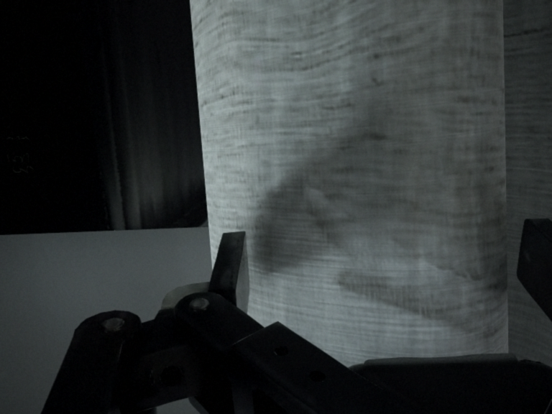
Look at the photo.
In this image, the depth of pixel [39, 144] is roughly 134 centimeters.
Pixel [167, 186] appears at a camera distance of 133 centimeters.
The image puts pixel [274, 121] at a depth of 15 centimeters.
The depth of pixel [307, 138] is 14 centimeters.
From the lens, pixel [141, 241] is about 139 centimeters away.
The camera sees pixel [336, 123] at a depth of 14 centimeters.
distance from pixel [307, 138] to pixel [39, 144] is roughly 136 centimeters
